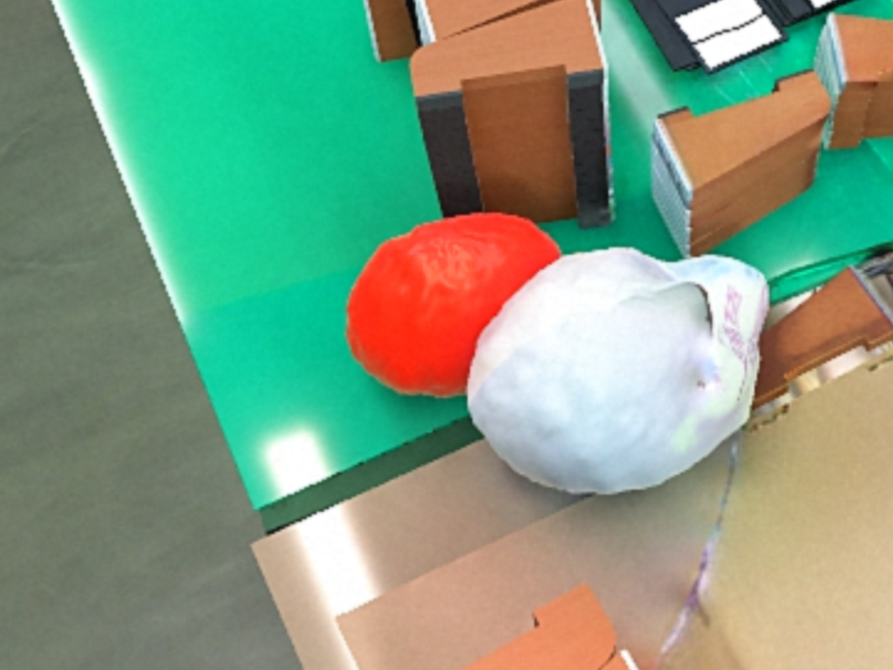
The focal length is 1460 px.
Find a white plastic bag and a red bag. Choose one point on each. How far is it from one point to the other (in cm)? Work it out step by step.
White plastic bag: at (654, 386), depth ~ 111.5 cm
Red bag: at (446, 283), depth ~ 114.3 cm
Gap across the image ~ 18.1 cm
Depth gap = 114.3 - 111.5 = 2.8 cm
Straight-line distance = sqrt(gap across the image**2 + depth gap**2) = sqrt(18.1**2 + 2.8**2) = 18.3 cm
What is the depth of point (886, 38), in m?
1.341
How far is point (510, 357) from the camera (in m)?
1.127
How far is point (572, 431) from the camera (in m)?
1.119
